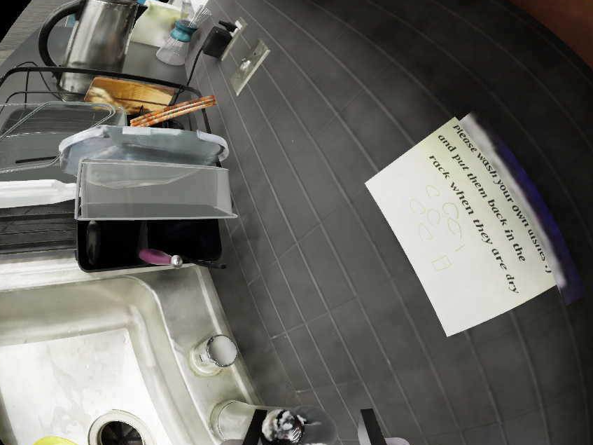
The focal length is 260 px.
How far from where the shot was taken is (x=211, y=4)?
0.636 metres

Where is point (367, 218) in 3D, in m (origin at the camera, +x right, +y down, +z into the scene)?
(0.075, -0.005, 0.262)

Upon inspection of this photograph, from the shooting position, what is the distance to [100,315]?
32.4cm

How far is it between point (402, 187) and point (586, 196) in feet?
0.585

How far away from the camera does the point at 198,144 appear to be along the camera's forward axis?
0.900 feet

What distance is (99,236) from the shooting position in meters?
0.180

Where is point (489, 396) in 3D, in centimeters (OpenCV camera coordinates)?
(18.6, 16.6, 15.4)

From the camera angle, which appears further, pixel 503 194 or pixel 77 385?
pixel 77 385

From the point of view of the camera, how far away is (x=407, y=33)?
21.5cm

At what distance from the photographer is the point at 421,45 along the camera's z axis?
206 mm

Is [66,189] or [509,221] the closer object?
[509,221]

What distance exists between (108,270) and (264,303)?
0.835 feet

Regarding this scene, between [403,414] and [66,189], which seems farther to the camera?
[403,414]

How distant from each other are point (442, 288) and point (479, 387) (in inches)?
4.50

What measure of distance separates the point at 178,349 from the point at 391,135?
366 millimetres

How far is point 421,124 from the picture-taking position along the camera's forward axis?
0.216 m

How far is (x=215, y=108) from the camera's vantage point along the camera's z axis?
51.3 cm
